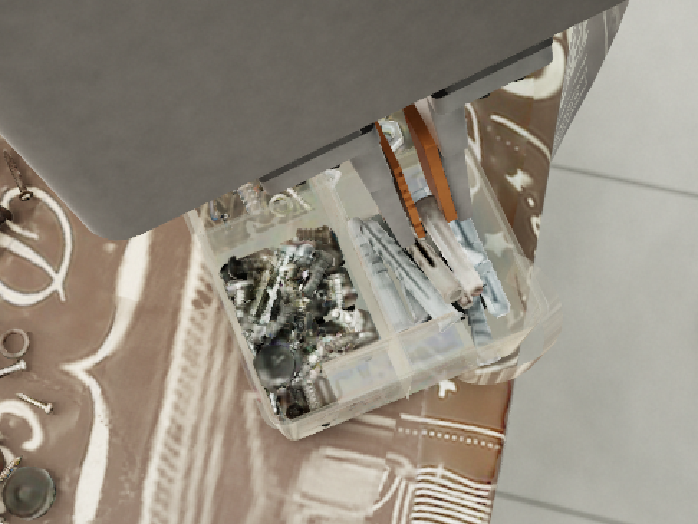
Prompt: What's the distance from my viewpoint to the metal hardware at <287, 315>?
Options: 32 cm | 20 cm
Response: 32 cm

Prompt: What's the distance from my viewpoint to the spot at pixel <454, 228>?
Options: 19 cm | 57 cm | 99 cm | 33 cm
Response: 33 cm

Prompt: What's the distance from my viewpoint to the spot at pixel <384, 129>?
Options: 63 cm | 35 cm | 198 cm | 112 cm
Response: 35 cm

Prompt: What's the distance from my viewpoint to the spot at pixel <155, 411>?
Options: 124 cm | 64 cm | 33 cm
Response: 33 cm

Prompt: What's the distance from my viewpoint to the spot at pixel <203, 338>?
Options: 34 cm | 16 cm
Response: 34 cm

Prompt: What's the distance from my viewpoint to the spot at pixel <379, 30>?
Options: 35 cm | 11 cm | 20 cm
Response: 20 cm

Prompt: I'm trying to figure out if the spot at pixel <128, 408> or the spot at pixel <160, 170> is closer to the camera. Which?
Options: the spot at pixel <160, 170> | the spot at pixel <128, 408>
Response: the spot at pixel <160, 170>

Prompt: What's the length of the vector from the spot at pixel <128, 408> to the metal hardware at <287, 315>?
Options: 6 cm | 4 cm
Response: 6 cm

